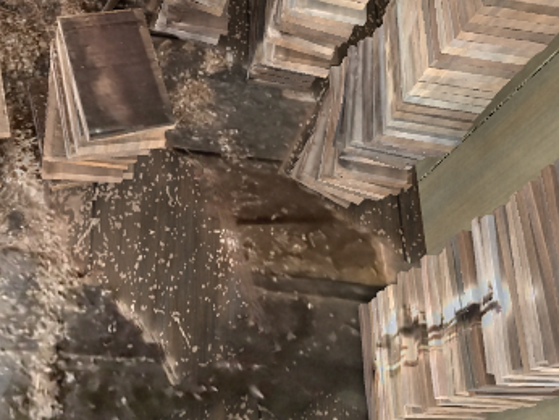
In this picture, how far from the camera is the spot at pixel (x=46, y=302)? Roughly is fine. I'd say 37 in.
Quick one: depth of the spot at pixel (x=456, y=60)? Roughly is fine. Estimated at 31 in.
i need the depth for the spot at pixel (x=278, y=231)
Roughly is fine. It's about 42 in away.
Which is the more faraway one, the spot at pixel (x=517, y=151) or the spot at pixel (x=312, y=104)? The spot at pixel (x=312, y=104) is deeper.
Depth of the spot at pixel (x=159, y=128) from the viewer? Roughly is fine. 34 in, roughly.
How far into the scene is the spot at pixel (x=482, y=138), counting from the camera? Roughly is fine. Depth: 39 in.
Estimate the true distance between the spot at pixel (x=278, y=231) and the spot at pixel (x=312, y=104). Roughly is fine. Just about 8 in.
